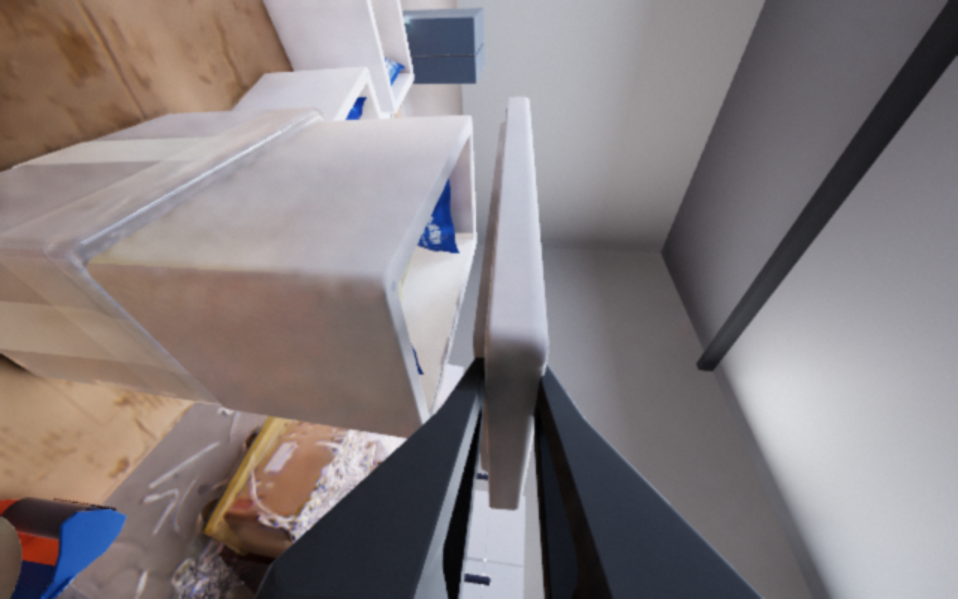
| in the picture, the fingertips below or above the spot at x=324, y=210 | below |
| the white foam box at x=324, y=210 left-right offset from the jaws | left by 10.5 centimeters |
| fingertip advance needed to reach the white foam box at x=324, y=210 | 9.4 centimeters |
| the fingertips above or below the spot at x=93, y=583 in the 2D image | above |
